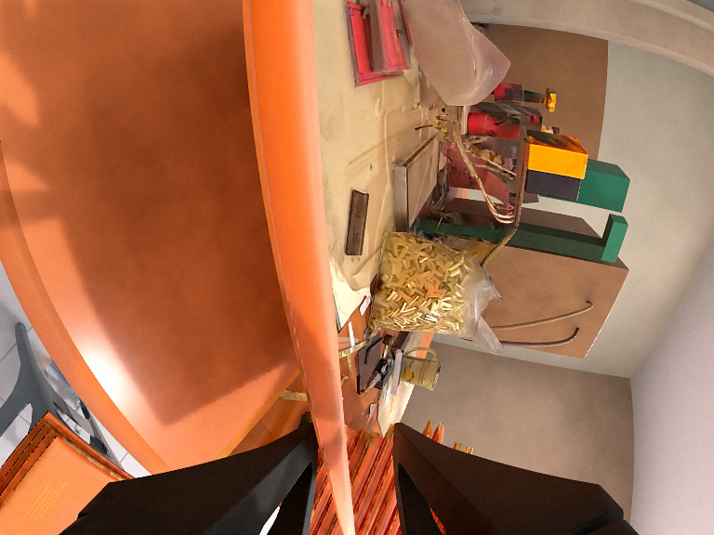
closest to lens, point x=357, y=307 or the translucent plastic bag @ x=449, y=60 ... translucent plastic bag @ x=449, y=60
larger camera distance the small dark tag @ x=357, y=207 or point x=464, y=205 ... point x=464, y=205
depth reading for point x=180, y=178 (cm) ... 15
distance to point x=70, y=469 minus distance to point x=215, y=352 (cm) ... 7
direct distance point x=180, y=178–point x=70, y=469 (cm) ... 52
range to point x=20, y=371 (cm) ... 37
point x=232, y=48 range from camera (cm) ... 15
